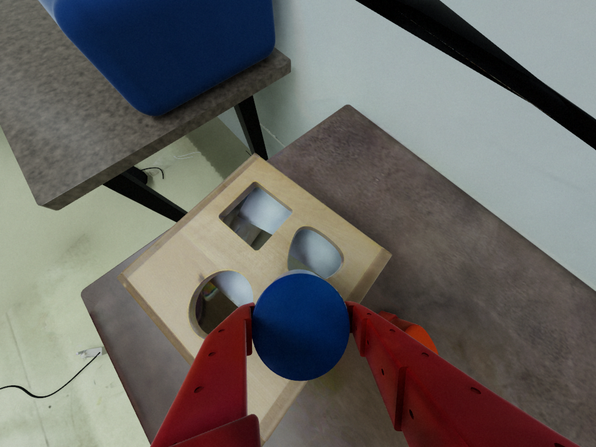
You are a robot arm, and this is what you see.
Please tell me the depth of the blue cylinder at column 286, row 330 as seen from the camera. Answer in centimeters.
6.6
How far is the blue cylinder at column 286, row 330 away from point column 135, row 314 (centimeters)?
28.9
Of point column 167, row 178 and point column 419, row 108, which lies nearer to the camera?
point column 419, row 108
